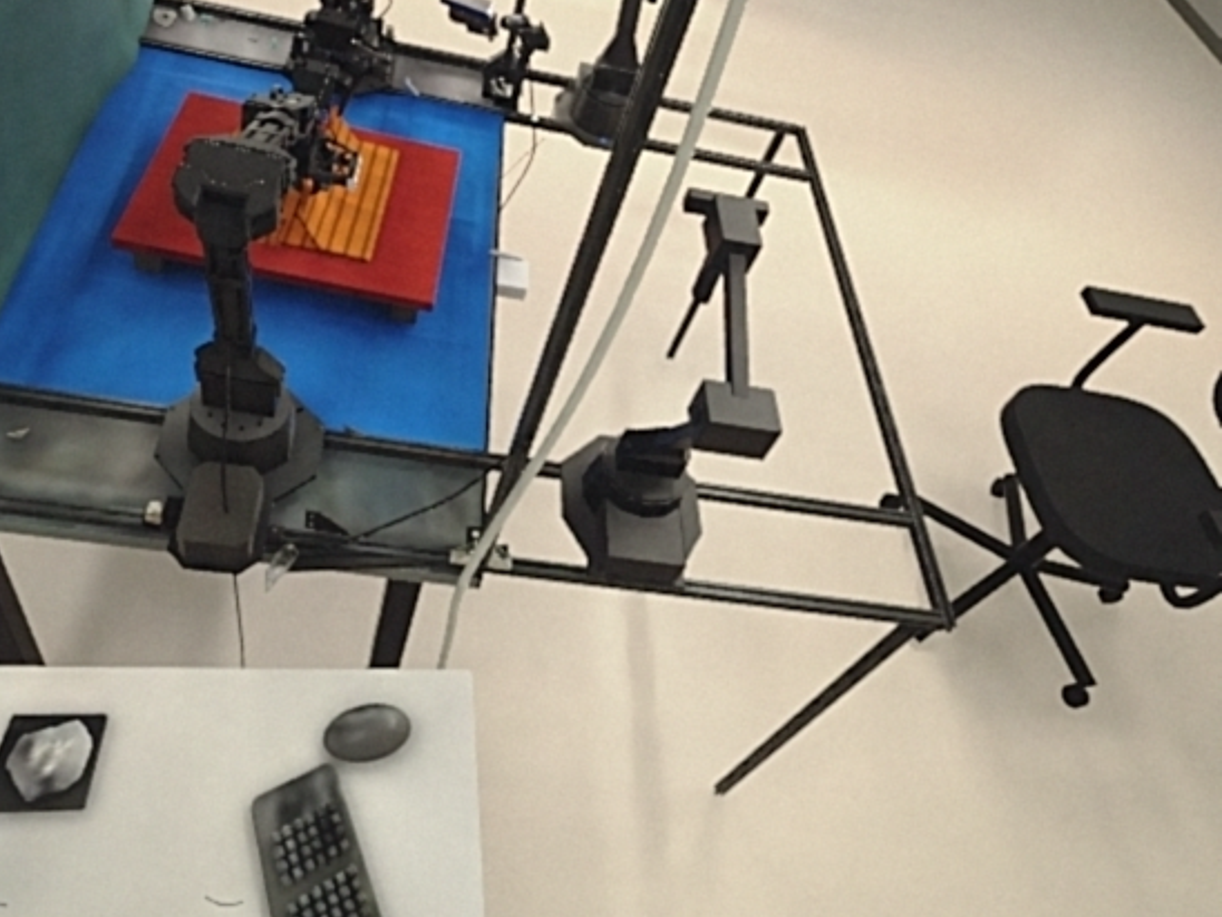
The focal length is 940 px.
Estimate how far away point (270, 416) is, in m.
1.17
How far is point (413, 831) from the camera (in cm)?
102.0
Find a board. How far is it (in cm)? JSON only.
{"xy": [413, 210], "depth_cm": 152.3}
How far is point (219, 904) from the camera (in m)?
0.94
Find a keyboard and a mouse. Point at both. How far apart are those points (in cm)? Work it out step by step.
Keyboard: at (295, 853), depth: about 96.3 cm
Mouse: at (342, 735), depth: about 104.3 cm
Difference across the image: about 10.2 cm
Depth difference = 104.3 - 96.3 = 8.0 cm
Total distance = sqrt(difference across the image^2 + depth difference^2) = sqrt(10.2^2 + 8.0^2) = 13.0 cm
